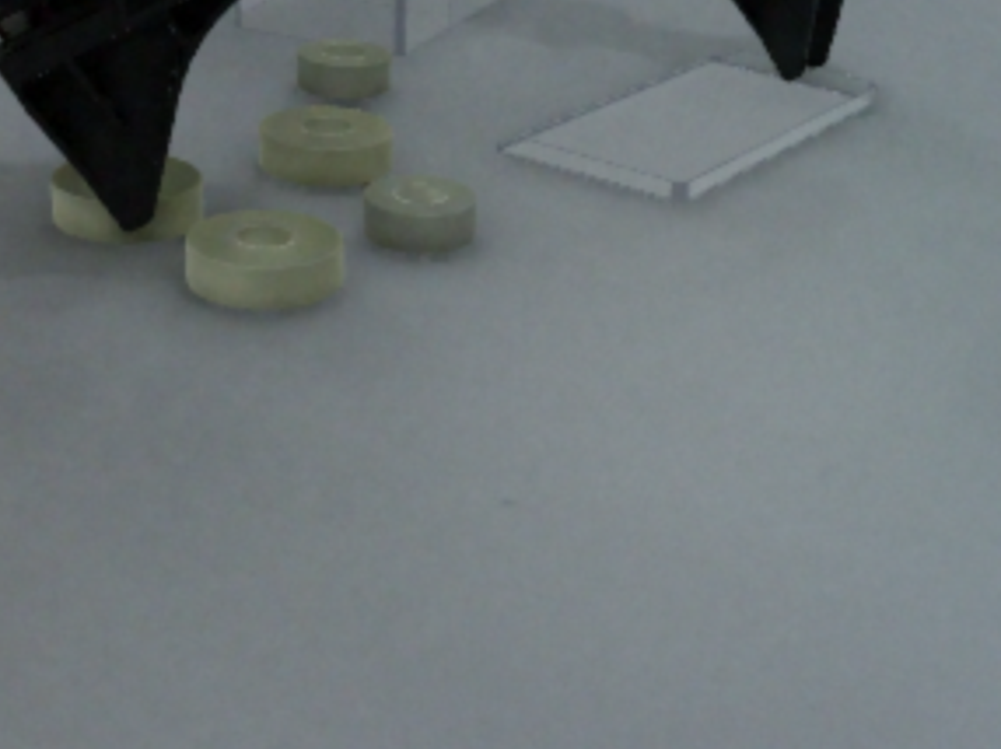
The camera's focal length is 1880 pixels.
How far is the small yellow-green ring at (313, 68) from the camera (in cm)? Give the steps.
Physical size ≈ 4.8 cm
Opposite edges: (294, 68), (392, 68)
Size in the image = 392 − 294 = 98 px
Depth = focal length × physical size / size in the image = 1880 × 4.8 / 98 = 92.1 cm
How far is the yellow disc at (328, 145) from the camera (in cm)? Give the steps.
Physical size ≈ 5.7 cm
Opposite edges: (259, 145), (392, 145)
Size in the image = 392 − 259 = 133 px
Depth = focal length × physical size / size in the image = 1880 × 5.7 / 133 = 80.6 cm
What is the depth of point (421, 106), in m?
0.942
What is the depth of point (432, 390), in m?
0.664
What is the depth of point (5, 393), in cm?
63.1
